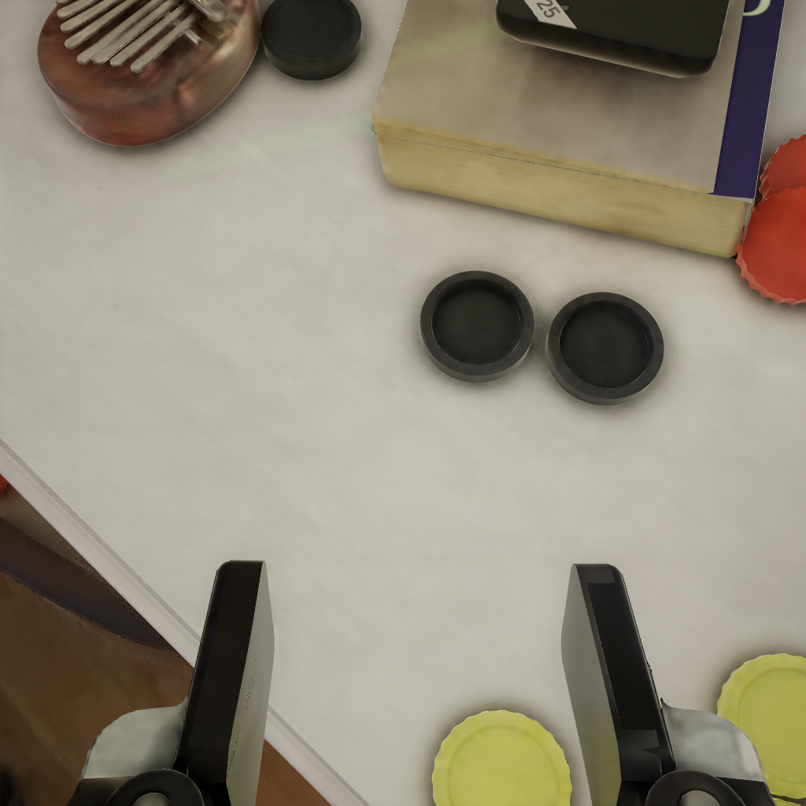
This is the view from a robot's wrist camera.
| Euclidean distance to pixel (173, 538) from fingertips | 0.102 meters |
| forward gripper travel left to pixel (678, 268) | 0.128 meters |
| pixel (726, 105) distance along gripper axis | 0.137 meters |
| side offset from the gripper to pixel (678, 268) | right 0.078 meters |
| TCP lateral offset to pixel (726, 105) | right 0.086 meters |
